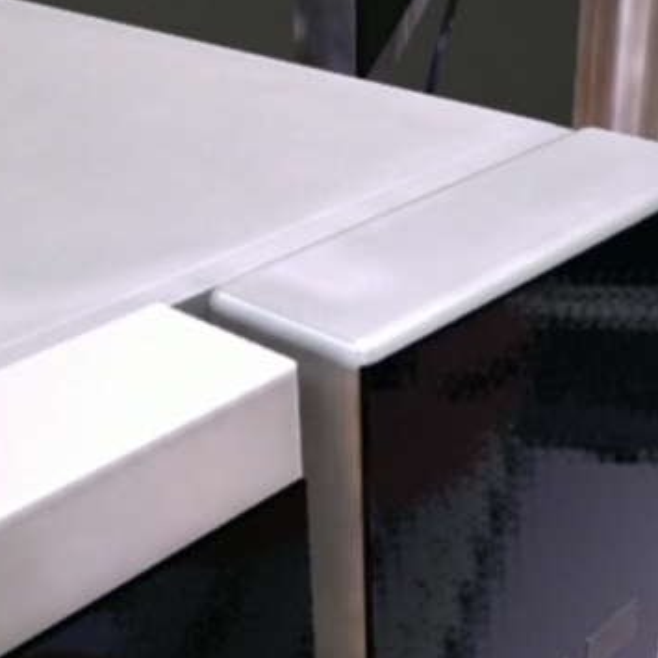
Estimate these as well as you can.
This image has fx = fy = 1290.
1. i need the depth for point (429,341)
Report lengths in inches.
about 5.4 in
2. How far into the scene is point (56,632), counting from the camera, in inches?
about 4.4 in
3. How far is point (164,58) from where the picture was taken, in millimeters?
about 233 mm
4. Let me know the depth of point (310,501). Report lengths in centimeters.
about 14.4 cm
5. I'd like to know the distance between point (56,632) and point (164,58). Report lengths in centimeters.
about 14.3 cm
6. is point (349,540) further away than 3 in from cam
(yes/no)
yes
